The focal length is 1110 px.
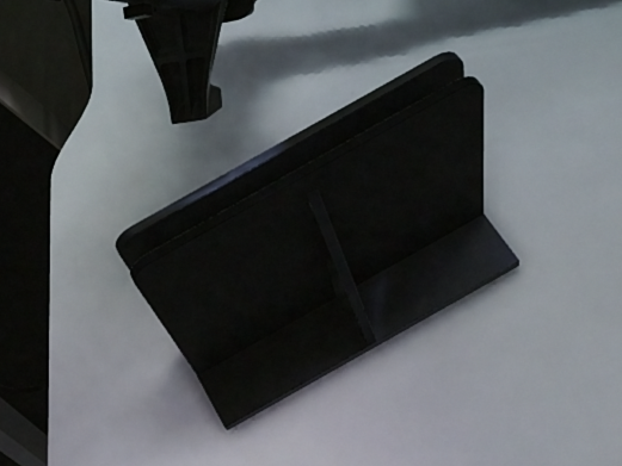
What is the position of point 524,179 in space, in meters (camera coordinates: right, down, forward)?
(0.104, -0.026, 0.559)

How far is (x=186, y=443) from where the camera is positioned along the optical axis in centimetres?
52.1

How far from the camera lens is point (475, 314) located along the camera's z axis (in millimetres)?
532

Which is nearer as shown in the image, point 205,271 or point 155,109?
point 205,271

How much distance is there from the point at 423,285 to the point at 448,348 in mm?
32

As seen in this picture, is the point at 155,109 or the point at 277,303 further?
the point at 155,109

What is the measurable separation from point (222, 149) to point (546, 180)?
16.6 centimetres

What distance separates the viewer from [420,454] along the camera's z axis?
50.5 cm

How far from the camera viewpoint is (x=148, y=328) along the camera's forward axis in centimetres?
55.0

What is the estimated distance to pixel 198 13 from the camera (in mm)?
488

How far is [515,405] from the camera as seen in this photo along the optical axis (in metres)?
0.510

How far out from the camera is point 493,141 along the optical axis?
1.874 feet

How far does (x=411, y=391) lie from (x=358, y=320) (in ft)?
0.139

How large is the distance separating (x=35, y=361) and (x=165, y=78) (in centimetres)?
55.1

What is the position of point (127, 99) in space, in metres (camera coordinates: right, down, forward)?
(-0.103, -0.075, 0.615)

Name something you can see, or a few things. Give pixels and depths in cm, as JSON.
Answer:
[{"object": "black knife stand", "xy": [359, 260], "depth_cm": 51.9}]

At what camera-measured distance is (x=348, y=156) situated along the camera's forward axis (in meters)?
0.438

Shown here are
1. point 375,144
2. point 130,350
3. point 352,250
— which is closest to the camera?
point 375,144
